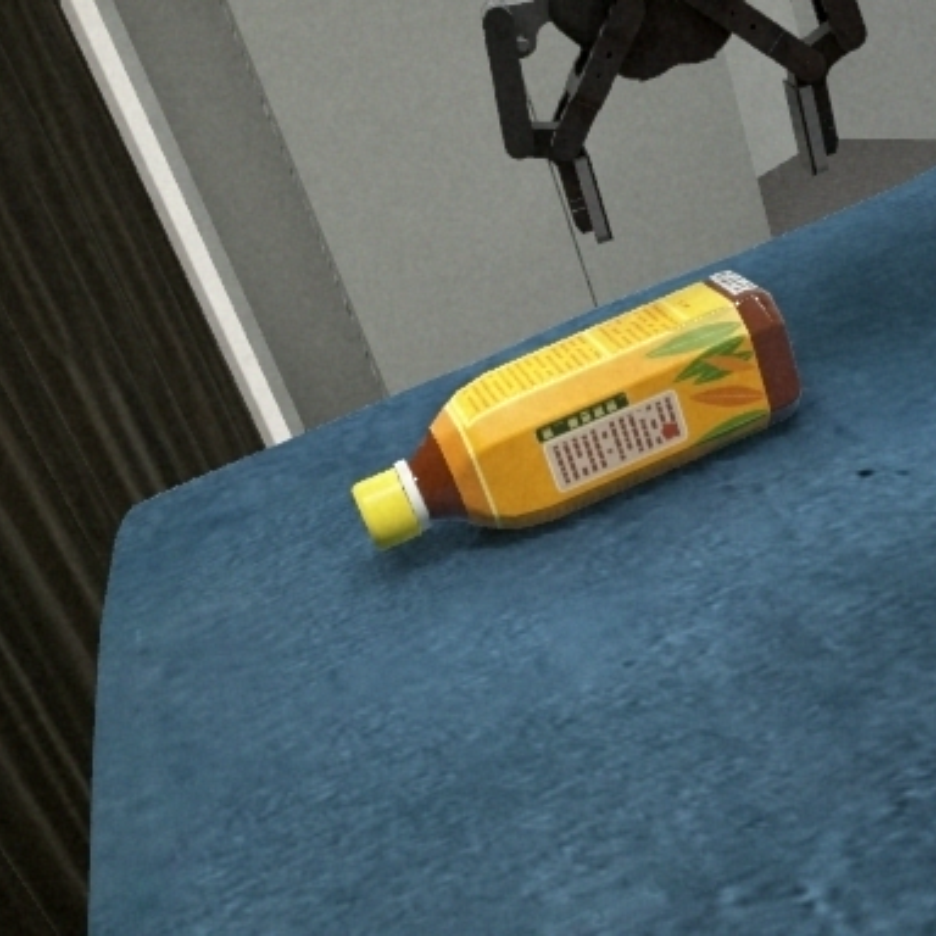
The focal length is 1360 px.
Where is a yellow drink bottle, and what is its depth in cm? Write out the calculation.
Pixel: (537, 461)
Edges: (407, 495), (787, 331)
Apparent size = √((787 - 407)² + (495 - 331)²) = 414 px
Real size ≈ 18.2 cm
Depth = focal length · real size / apparent size = 1360 · 18.2 / 414 = 59.8 cm
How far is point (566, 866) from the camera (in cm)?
42.4
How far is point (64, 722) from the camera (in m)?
0.961
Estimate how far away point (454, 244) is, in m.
2.284
